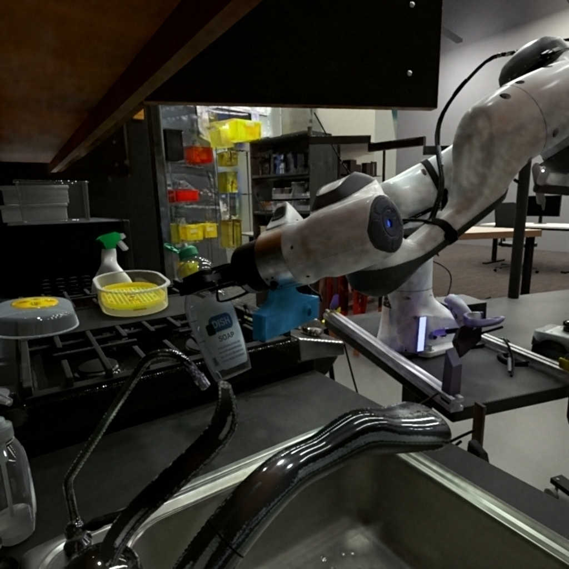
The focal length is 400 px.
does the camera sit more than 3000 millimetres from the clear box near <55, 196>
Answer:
no
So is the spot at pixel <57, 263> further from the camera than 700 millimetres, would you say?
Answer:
yes
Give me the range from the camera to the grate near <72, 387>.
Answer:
622 millimetres
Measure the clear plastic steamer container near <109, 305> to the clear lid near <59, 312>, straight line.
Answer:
135 millimetres
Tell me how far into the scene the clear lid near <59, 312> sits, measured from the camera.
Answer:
855 millimetres
